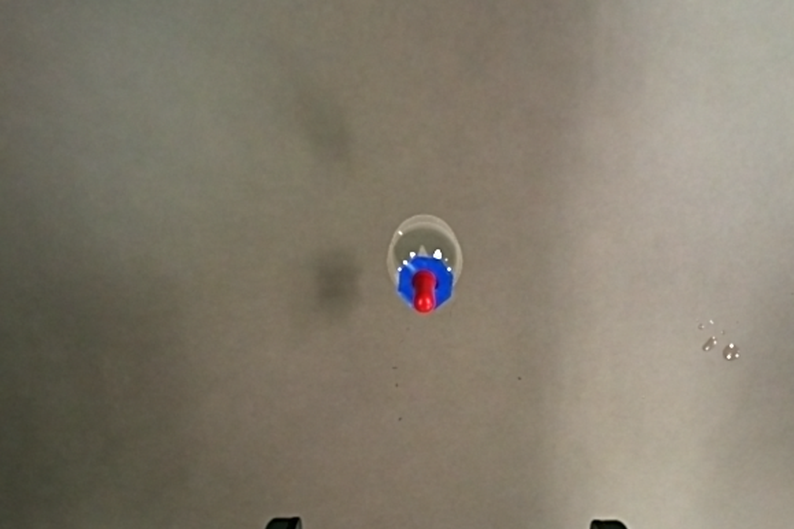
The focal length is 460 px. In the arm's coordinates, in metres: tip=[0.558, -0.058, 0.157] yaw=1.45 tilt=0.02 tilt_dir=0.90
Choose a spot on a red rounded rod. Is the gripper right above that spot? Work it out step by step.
Red rounded rod: at (421, 291)
Spot straight below the gripper: (429, 300)
Offset right in the image ≈ -0.004 m
Offset up in the image ≈ 0.003 m
Image right, in the arm's axes = (cos(yaw), sin(yaw)) = (cos(1.45), sin(1.45)) = (0.121, 0.993)
Image up, in the arm's axes = (-sin(yaw), cos(yaw)) = (-0.993, 0.121)
Move = offset right × image right + offset up × image up = -0.004 × (0.121, 0.993) + 0.003 × (-0.993, 0.121) = (-0.003, -0.004) m
Target = tip + move = (0.558, -0.058) + (-0.003, -0.004) = (0.555, -0.062) m
Distance to move = √((-0.003)² + (-0.004)²) = 0.005 m
Lined up (within 0.02 m)? 0.005 < 0.02, so yes
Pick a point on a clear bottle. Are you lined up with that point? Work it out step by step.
Clear bottle: at (434, 254)
Spot straight below the gripper: (429, 300)
Offset right in the image ≈ 0.005 m
Offset up in the image ≈ 0.008 m
Image right, in the arm's axes = (cos(yaw), sin(yaw)) = (cos(1.45), sin(1.45)) = (0.121, 0.993)
Image up, in the arm's axes = (-sin(yaw), cos(yaw)) = (-0.993, 0.121)
Move = offset right × image right + offset up × image up = 0.005 × (0.121, 0.993) + 0.008 × (-0.993, 0.121) = (-0.007, 0.006) m
Target = tip + move = (0.558, -0.058) + (-0.007, 0.006) = (0.551, -0.052) m
Distance to move = √((-0.007)² + 0.006²) = 0.009 m
Lined up (within 0.02 m)? 0.009 < 0.02, so yes
